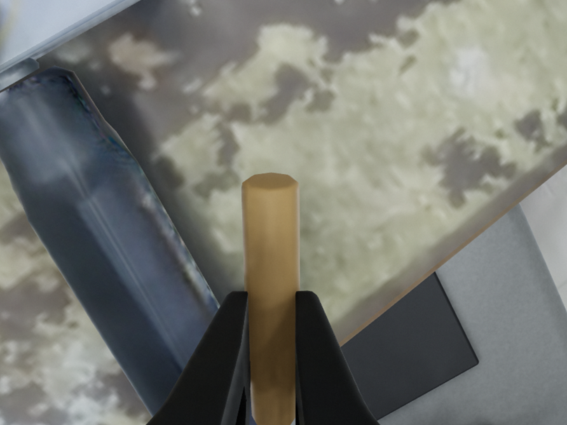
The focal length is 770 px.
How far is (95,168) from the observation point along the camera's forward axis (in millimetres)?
137

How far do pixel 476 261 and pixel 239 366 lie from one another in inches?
33.28

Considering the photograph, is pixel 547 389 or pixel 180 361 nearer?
pixel 180 361

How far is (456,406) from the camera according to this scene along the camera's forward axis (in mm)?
971

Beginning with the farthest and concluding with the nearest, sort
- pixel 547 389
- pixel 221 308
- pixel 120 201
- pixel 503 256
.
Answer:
1. pixel 547 389
2. pixel 503 256
3. pixel 120 201
4. pixel 221 308

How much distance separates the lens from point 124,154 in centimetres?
14.2

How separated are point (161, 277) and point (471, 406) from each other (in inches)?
35.49

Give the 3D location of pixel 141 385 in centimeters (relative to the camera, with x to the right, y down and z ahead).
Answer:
(-2.7, 3.3, 14.9)

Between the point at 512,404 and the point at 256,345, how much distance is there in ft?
3.071

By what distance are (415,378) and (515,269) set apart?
0.180 meters

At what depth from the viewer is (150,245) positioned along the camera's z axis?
5.62 inches

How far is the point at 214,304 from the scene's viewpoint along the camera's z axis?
151 mm

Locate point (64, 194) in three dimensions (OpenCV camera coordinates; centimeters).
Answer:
(-3.9, -0.3, 13.5)

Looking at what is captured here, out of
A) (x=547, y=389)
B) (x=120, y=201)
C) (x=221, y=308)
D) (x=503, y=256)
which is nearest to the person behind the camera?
(x=221, y=308)

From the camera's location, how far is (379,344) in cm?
92.1

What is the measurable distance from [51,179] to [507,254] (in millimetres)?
847

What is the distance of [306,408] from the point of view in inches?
3.61

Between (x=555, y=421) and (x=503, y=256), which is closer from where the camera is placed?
(x=503, y=256)

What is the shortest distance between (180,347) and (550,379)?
0.931m

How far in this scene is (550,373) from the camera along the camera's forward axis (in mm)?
978

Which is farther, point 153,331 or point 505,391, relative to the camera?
point 505,391

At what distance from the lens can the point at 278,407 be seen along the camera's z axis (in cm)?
12.8

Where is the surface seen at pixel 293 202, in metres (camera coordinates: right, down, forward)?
(0.002, -0.002, 0.116)
